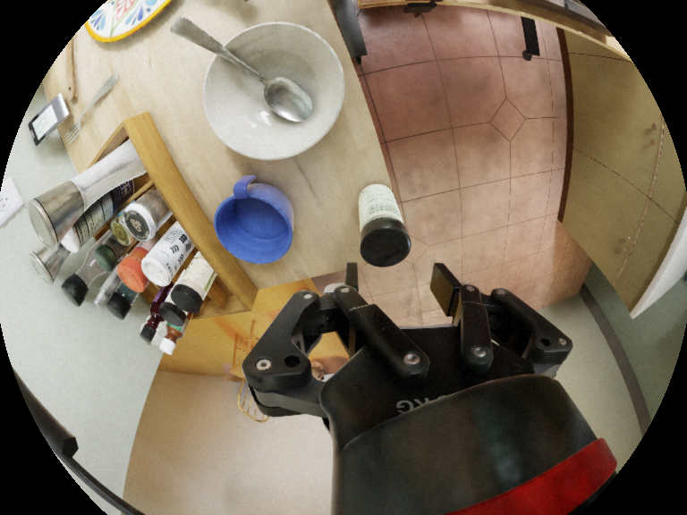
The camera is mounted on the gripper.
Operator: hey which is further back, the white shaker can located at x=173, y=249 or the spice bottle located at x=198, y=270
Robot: the spice bottle
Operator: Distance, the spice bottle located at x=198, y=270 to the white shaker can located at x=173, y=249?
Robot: 54 millimeters
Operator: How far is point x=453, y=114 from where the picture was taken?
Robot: 973 millimeters
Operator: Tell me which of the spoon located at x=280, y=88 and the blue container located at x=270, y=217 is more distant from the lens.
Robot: the blue container
